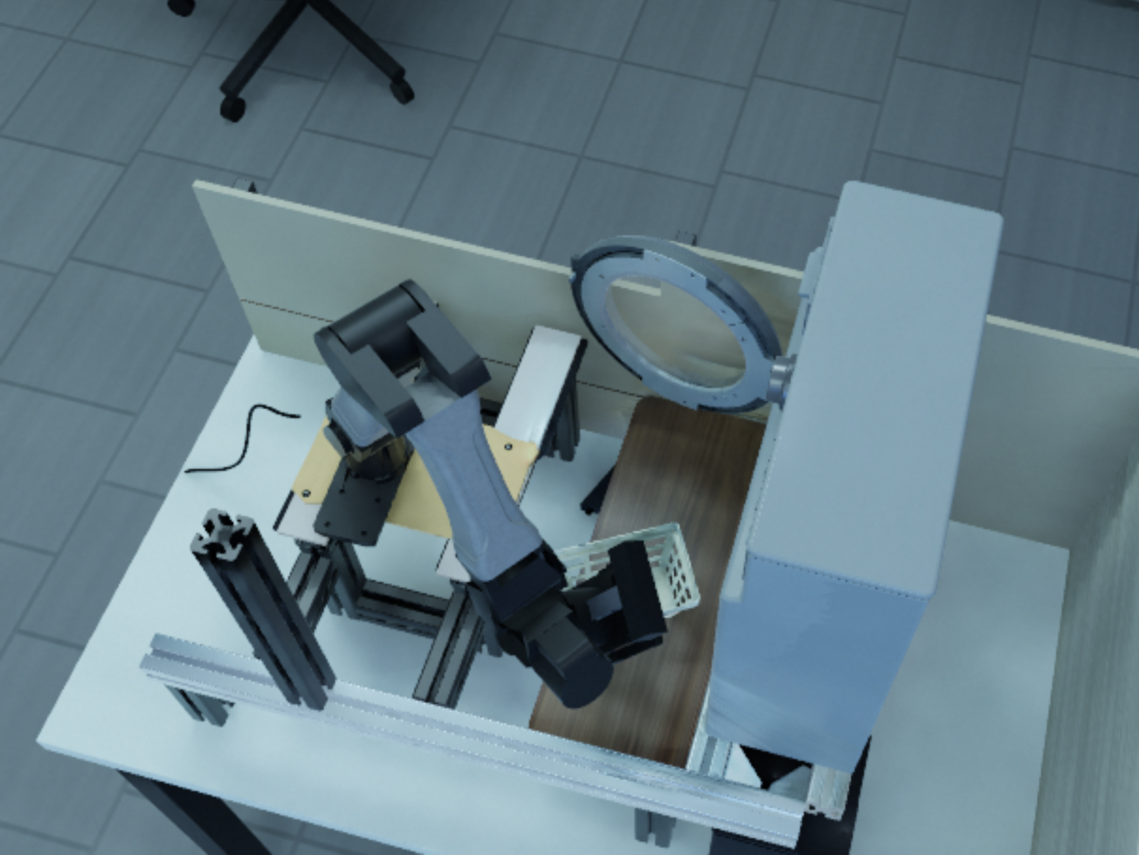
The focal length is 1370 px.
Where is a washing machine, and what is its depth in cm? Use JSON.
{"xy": [812, 678], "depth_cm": 119.9}
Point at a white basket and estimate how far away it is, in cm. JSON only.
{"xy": [592, 548], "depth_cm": 148.7}
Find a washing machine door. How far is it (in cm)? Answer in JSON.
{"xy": [693, 351], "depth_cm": 145.7}
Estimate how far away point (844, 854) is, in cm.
138.9
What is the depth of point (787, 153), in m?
3.05
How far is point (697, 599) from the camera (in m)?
1.45
